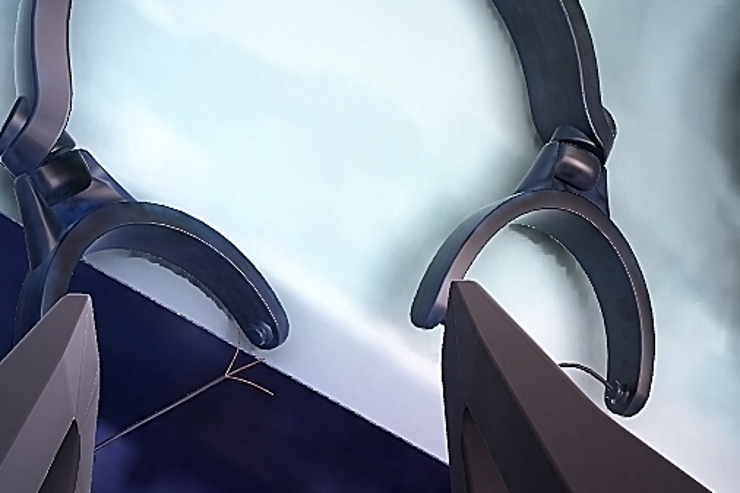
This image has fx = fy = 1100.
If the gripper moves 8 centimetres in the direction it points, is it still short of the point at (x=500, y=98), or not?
yes
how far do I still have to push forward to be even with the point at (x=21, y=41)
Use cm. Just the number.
12.3
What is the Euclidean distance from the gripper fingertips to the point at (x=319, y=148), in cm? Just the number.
16.6
